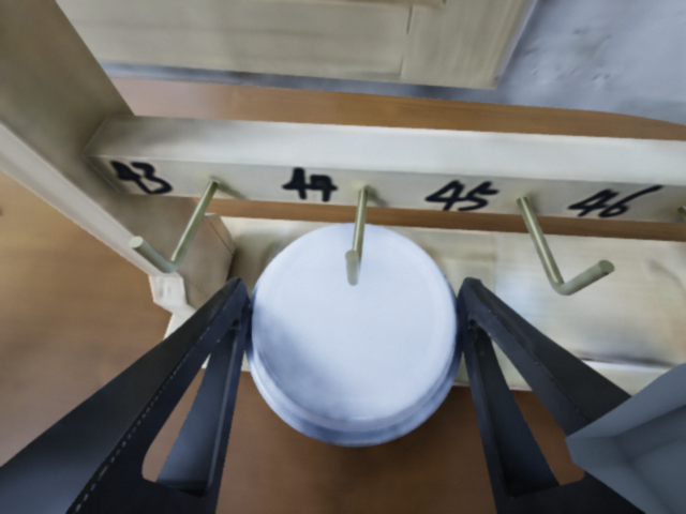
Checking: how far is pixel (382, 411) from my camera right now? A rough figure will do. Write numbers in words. eight centimetres
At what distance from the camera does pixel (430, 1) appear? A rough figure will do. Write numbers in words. nineteen centimetres
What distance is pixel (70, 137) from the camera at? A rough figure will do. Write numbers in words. seven centimetres
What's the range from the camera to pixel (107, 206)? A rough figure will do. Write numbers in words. eight centimetres
